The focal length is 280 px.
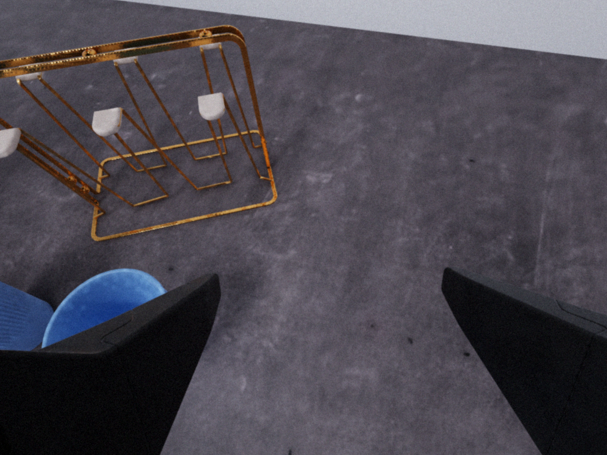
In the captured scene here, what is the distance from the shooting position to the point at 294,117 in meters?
0.432

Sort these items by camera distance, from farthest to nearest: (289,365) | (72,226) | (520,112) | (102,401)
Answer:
(520,112) → (72,226) → (289,365) → (102,401)

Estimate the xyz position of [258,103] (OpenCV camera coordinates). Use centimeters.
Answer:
(-7.1, -20.0, 45.0)

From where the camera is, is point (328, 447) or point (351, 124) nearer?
point (328, 447)

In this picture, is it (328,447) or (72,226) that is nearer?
(328,447)

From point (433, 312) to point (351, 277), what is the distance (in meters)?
0.092

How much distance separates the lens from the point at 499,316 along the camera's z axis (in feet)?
0.256

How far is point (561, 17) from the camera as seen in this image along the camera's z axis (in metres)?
0.450

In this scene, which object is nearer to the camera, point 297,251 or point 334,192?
point 297,251

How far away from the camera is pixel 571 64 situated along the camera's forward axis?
1.547 feet

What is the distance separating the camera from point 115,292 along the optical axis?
0.227 metres

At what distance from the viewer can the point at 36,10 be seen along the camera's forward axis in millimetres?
605

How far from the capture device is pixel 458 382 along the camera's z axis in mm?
260

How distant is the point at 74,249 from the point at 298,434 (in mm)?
331

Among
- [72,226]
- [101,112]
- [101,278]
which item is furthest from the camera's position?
[72,226]

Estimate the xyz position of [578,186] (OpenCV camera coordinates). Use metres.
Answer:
(0.357, -0.054, 0.358)

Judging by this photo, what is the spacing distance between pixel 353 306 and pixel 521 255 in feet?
0.672

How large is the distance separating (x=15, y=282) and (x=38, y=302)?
68 millimetres

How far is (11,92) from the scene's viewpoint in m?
0.480

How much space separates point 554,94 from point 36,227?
77.0cm

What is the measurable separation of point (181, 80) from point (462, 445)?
615 mm

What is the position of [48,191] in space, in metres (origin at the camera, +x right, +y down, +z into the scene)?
(-0.348, -0.049, 0.380)

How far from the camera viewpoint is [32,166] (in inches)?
15.80
